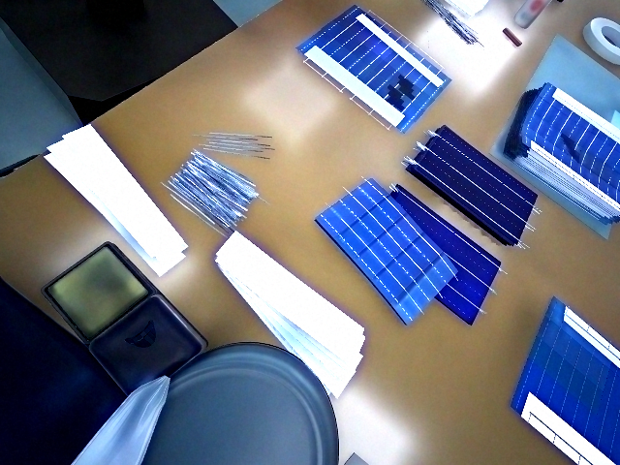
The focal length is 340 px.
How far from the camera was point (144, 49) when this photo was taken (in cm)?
107.1

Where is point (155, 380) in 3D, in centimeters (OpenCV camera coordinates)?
(-13.0, 12.4, 28.5)

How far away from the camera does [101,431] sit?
0.263 meters

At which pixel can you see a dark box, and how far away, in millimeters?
[159, 325], 306 millimeters

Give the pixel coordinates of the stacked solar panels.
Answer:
(595, 152)

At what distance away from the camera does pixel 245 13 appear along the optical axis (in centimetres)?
157.5

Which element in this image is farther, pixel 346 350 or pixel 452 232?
pixel 452 232

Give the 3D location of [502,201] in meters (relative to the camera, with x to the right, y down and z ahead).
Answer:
(0.278, -0.044, 0.491)

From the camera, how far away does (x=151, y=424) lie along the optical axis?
0.273 meters

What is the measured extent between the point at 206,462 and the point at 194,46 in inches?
47.48

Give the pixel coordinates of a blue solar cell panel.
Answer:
[377, 67]

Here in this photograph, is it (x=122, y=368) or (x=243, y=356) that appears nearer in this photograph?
(x=122, y=368)

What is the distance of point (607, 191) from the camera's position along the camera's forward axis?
1.820 ft

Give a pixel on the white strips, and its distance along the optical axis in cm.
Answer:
(307, 318), 35.9 cm

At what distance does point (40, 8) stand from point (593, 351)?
5.165 ft

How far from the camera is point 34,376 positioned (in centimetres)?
28.4

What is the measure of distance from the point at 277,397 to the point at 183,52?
1.145 meters

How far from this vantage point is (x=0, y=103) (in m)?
1.142

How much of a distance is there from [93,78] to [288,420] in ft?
3.625

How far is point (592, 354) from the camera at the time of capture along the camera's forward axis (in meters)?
0.456

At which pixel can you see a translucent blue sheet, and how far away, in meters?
(572, 79), 0.684 meters

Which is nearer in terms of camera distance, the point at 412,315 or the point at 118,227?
the point at 118,227
